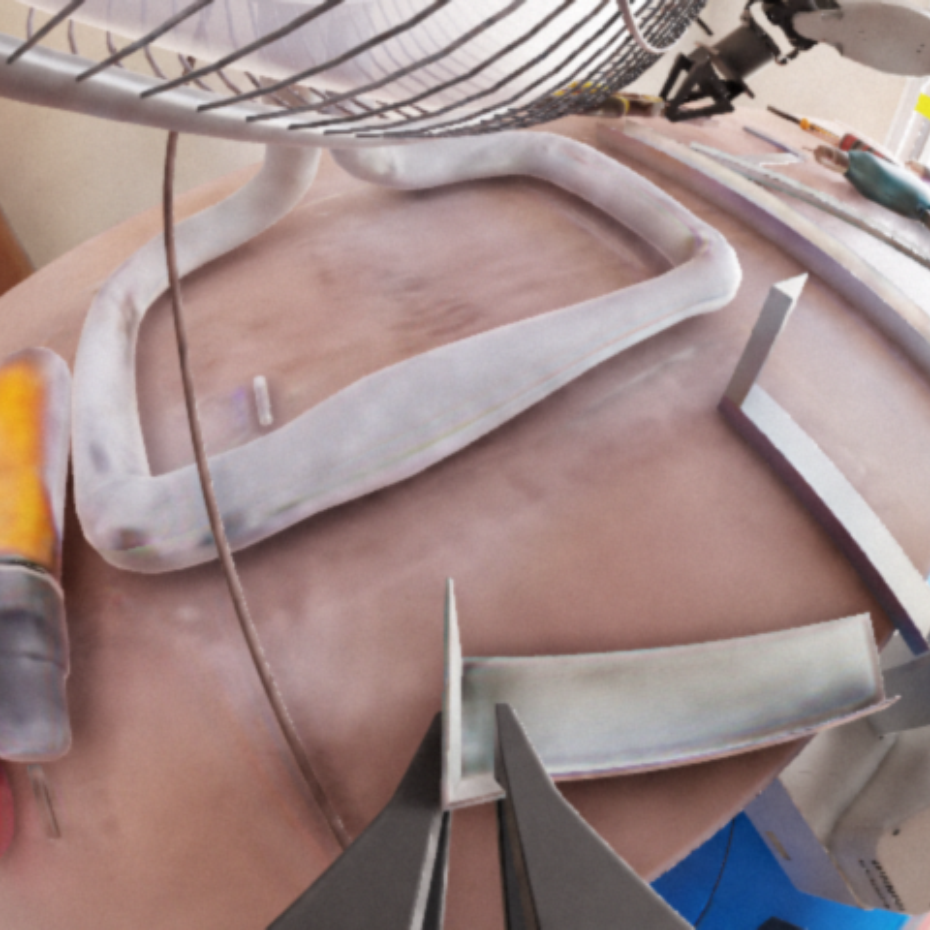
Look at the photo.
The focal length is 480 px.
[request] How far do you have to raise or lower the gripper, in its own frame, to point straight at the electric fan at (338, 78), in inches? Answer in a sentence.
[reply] The gripper's vertical error to the electric fan at (338, 78), expressed in its own frame, is 5.1 in up.
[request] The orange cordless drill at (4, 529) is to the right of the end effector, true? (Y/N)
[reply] N
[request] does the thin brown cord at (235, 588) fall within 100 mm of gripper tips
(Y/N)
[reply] Y
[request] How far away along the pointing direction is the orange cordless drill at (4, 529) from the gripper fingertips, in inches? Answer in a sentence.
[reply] Only counting the approach direction, the orange cordless drill at (4, 529) is forward of the fingertip plane by 1.4 in.
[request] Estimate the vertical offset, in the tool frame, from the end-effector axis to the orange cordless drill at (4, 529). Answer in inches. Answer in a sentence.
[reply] The up/down offset of the orange cordless drill at (4, 529) from the tool axis, in the tool frame, is 0.9 in up.
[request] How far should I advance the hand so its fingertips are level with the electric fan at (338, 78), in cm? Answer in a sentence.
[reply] Projected onto the approach axis, the distance from the fingertips to the electric fan at (338, 78) comes to 1.0 cm.
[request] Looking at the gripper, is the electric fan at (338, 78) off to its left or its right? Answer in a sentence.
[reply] The electric fan at (338, 78) lies to the gripper's left.
